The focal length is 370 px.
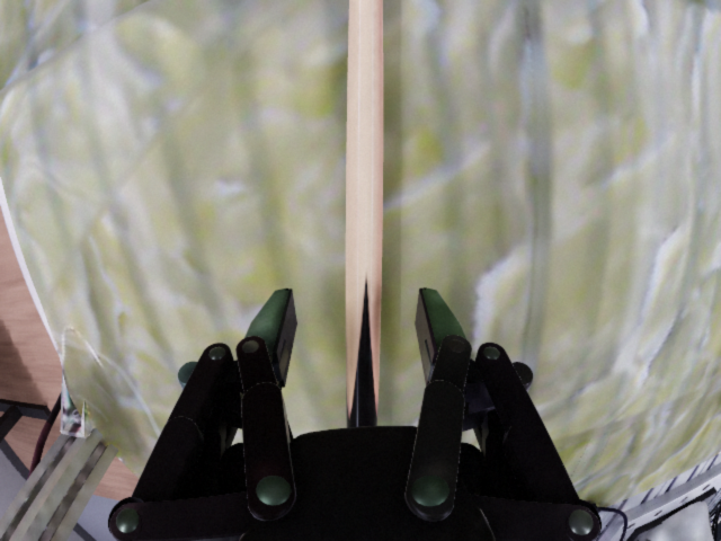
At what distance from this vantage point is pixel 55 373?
116.8 centimetres

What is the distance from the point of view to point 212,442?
9.2 cm

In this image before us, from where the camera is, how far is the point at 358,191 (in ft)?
0.45

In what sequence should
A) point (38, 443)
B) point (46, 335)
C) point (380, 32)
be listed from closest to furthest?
point (380, 32), point (38, 443), point (46, 335)

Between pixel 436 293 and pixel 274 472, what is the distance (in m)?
0.10

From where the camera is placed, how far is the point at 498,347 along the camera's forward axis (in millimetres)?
113

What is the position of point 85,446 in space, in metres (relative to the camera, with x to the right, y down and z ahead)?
(-0.175, 0.112, 0.171)

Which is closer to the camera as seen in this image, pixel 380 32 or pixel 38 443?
pixel 380 32

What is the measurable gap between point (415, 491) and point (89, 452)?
0.23 meters

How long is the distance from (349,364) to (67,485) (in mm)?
191

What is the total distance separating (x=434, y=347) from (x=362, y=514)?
0.07m

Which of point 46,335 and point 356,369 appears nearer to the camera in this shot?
point 356,369

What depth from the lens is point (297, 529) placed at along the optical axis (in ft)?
0.20

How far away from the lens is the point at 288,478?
68 millimetres

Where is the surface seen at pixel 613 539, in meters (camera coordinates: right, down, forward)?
(0.301, 0.320, 0.286)

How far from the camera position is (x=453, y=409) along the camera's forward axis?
0.08 m

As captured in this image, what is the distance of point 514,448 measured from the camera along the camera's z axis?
0.08 metres
